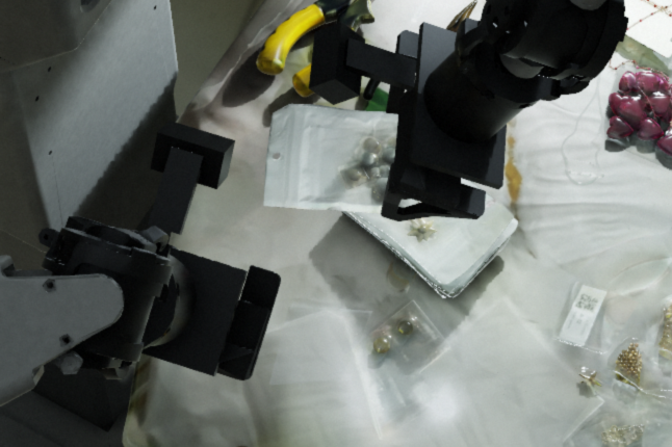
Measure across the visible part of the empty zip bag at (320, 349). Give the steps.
Real span ≈ 5.4 cm
Edges: (319, 381), (323, 307)
Apparent span = sqrt((323 - 319)^2 + (381 - 307)^2) = 74 px
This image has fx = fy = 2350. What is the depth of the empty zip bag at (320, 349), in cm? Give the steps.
Depth = focal length * real span / apparent span = 2350 * 5.4 / 74 = 171.5 cm
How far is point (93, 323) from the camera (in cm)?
122.9
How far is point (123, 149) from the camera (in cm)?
175.9
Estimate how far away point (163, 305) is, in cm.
132.6
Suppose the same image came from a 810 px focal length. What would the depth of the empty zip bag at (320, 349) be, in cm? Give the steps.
Depth = focal length * real span / apparent span = 810 * 5.4 / 74 = 59.1 cm
